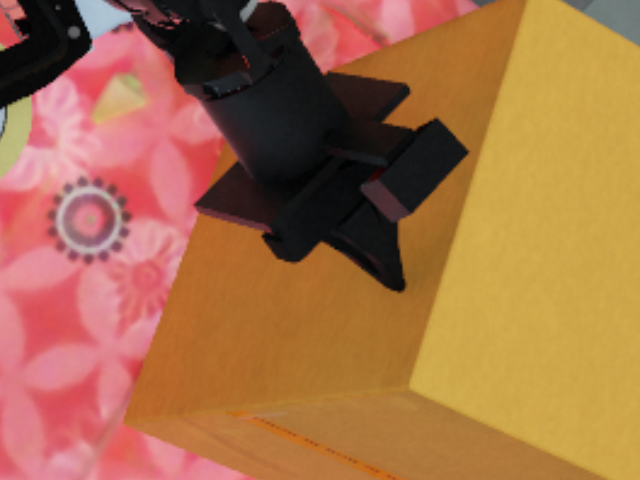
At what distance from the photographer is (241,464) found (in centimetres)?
124.2

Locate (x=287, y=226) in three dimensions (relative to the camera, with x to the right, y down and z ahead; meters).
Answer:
(-0.015, -0.006, 0.900)

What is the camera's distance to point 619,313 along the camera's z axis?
99.3cm

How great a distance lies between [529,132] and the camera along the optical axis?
0.982 metres

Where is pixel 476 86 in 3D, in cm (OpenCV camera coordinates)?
(8.3, -8.2, 100.4)

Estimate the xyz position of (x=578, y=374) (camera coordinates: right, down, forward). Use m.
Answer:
(0.133, 0.069, 0.976)

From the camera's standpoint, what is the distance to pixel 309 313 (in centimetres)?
106.4

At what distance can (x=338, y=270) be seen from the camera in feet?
3.463

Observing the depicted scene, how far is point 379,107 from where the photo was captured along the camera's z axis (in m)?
0.922

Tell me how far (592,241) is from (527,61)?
3.95 inches

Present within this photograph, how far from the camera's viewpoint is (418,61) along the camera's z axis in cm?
108.2

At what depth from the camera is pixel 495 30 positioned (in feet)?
3.322

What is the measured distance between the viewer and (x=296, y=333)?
1.067m
